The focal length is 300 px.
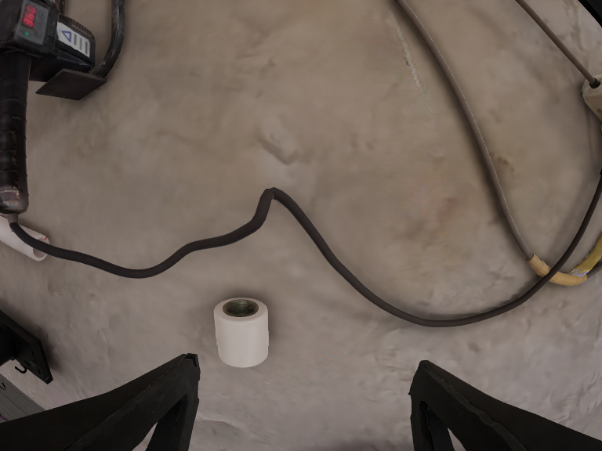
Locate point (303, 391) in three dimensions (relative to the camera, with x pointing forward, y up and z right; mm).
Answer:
(258, -160, 3)

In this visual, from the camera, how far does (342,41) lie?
19.4cm

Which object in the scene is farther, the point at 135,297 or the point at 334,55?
the point at 135,297

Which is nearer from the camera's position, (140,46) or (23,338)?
(140,46)

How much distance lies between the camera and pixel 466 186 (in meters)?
0.204

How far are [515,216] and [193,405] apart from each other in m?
0.251

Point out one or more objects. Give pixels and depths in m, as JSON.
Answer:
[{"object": "long cable", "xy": [464, 106], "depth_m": 0.186}, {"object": "white pipe fitting", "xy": [237, 318], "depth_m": 0.207}]

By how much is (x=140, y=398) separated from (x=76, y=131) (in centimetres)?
30.0

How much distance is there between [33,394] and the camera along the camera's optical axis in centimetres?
36.8

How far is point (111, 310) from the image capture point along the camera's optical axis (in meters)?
0.272

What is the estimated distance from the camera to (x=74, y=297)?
27.9 centimetres

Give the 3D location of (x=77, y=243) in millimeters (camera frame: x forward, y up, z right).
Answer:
(262, -20, -241)

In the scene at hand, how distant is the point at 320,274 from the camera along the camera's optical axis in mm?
232

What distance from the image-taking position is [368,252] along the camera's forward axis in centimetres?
22.4

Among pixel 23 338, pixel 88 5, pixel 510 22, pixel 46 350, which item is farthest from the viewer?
pixel 46 350

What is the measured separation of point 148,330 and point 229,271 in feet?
0.405

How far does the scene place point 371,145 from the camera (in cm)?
20.8

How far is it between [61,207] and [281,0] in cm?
30.3
